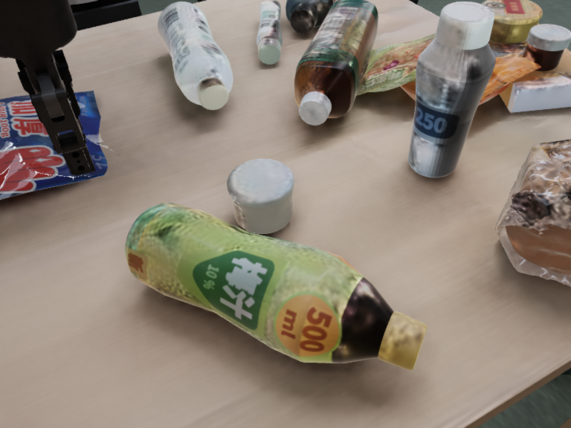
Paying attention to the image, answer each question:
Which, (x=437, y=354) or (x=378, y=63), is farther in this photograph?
(x=378, y=63)

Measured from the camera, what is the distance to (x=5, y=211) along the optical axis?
413 mm

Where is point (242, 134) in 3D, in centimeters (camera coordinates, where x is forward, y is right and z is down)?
(47.7, -4.5, -8.3)

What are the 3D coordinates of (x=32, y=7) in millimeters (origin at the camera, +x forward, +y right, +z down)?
(333, -186, -152)

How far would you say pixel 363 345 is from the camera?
0.842ft

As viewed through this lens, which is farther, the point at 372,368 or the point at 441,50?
the point at 441,50

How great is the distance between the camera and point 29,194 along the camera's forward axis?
428 mm

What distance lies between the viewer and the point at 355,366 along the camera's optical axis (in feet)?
0.97

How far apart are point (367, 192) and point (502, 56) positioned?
254 mm

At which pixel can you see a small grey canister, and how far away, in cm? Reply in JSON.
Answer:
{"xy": [259, 220], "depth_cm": 36.4}

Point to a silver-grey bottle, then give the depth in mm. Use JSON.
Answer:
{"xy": [450, 104], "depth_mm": 353}

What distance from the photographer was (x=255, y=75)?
0.56m

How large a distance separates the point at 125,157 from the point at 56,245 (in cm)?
11.8

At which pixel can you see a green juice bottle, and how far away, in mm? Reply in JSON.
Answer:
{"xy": [185, 251], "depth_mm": 291}

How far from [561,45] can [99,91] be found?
1.693 feet

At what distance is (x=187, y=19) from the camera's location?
54.0 centimetres

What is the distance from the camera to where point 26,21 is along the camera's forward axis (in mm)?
336

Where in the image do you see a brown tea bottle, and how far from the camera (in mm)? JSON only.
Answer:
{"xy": [336, 76], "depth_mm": 441}

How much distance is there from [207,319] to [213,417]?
69mm

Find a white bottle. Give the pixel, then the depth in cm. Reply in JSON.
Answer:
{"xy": [178, 40], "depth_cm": 51.4}

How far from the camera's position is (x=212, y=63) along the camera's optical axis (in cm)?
47.4

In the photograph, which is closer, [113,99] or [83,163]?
[83,163]
